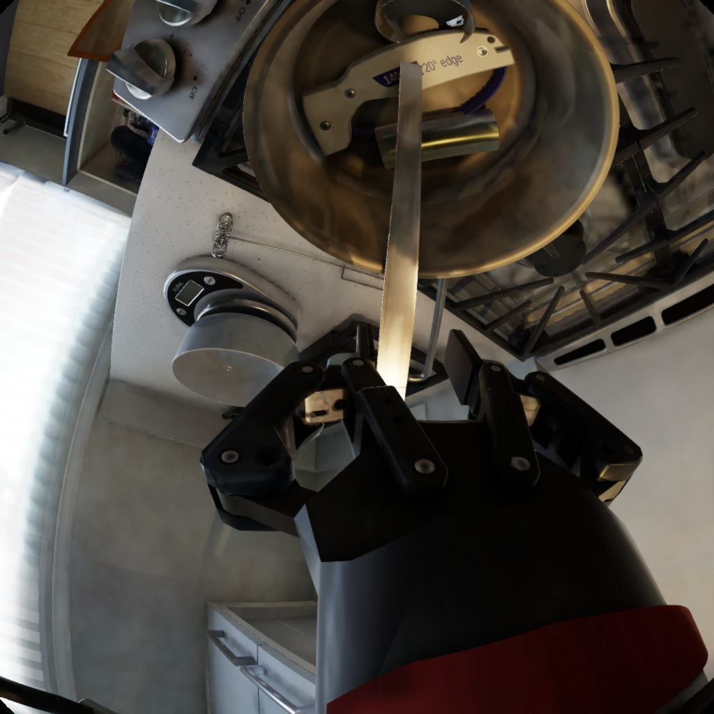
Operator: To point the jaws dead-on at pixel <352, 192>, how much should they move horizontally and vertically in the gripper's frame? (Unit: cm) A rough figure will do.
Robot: 3 centimetres left, 7 centimetres up.
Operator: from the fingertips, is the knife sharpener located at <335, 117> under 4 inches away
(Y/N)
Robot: N.
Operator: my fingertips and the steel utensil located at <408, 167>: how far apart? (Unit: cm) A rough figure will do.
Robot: About 10 centimetres.
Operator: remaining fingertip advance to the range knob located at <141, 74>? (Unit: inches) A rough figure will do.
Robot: About 3 inches.
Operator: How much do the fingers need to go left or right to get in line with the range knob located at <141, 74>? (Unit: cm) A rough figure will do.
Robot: 18 centimetres left.
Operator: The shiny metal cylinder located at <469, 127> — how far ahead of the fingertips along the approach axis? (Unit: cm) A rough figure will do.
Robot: About 7 centimetres.
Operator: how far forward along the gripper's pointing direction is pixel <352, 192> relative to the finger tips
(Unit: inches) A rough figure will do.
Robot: About 3 inches.
